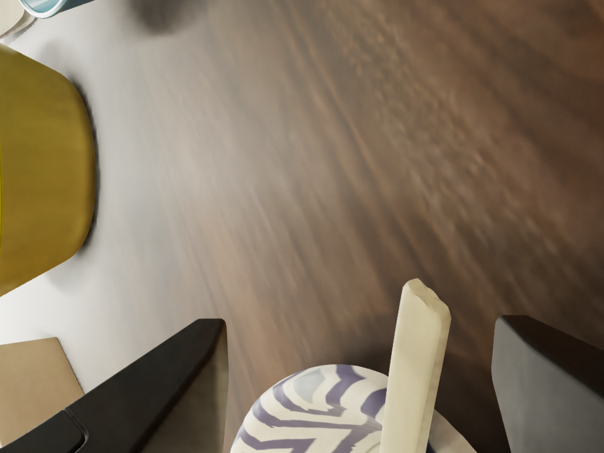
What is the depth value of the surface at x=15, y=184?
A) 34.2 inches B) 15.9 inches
B
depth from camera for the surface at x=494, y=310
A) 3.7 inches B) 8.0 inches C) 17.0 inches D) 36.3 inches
B
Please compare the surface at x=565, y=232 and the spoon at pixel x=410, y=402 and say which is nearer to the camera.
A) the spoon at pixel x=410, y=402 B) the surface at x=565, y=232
A
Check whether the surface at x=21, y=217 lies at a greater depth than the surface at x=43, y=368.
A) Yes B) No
B
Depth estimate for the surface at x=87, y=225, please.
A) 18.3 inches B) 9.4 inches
A
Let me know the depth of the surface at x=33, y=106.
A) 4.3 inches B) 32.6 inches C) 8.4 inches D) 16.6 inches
D
